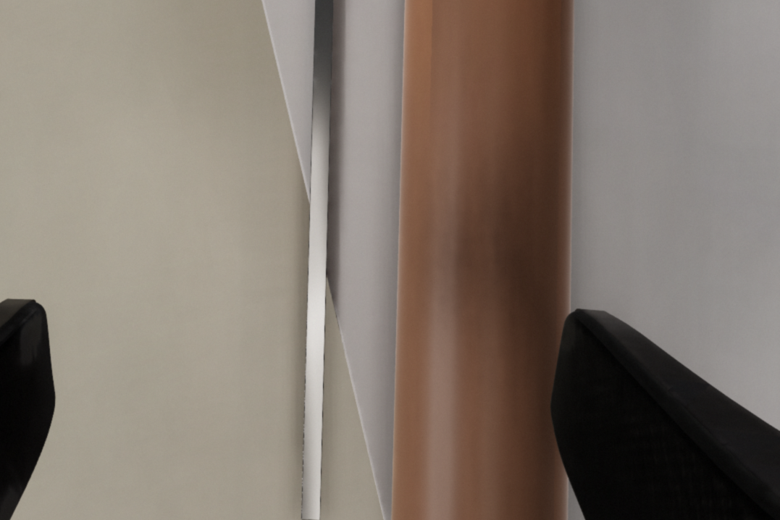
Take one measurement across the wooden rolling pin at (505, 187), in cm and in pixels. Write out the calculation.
Physical size ~ 3.9 cm
Endpoints: (399, 186), (572, 188)
Size in the image = sqrt((572 - 399)**2 + (188 - 186)**2) = 173 px
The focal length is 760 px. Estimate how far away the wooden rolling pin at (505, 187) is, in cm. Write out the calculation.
Distance = focal length * physical size / size in the image = 760 * 3.9 / 173 = 17.1 cm
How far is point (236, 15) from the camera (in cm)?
22.5
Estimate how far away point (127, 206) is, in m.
0.22
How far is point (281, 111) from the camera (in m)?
0.22
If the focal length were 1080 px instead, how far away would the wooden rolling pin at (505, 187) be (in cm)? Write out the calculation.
Distance = focal length * physical size / size in the image = 1080 * 3.9 / 173 = 24.3 cm
